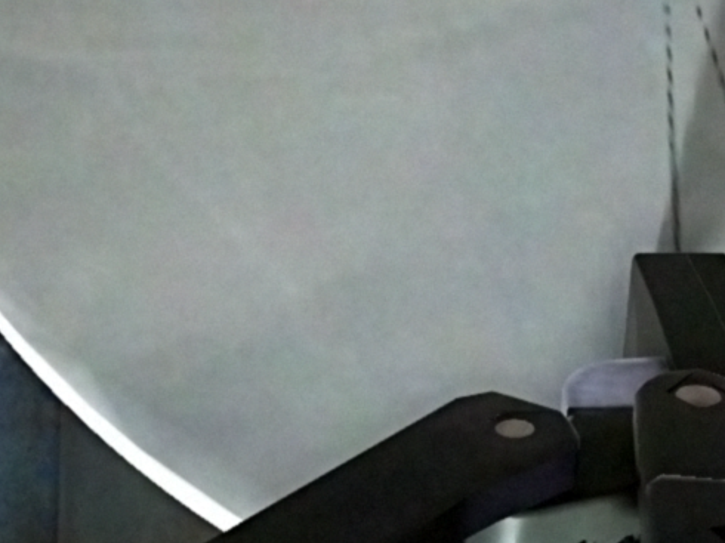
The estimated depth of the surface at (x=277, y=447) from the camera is 16.3 cm.
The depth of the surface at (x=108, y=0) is 19.1 cm.
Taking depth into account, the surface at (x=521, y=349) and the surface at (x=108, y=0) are 7.7 cm apart.
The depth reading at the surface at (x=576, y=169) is 19.2 cm.
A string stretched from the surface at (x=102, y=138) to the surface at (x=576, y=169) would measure 6.7 cm.
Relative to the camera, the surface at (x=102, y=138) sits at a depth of 18.0 cm.
